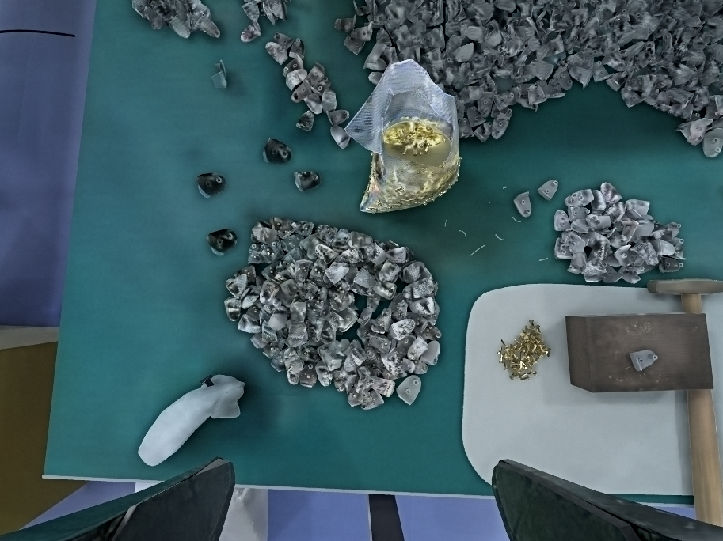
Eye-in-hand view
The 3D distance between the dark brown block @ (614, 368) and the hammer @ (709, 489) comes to 0.17 m.
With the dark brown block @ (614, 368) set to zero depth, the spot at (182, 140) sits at 0.06 m.
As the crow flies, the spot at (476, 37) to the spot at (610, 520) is 0.50 m.
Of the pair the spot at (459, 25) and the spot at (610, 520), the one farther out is the spot at (459, 25).
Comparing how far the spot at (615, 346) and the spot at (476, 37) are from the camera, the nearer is the spot at (615, 346).
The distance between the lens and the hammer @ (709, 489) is 0.38 m.
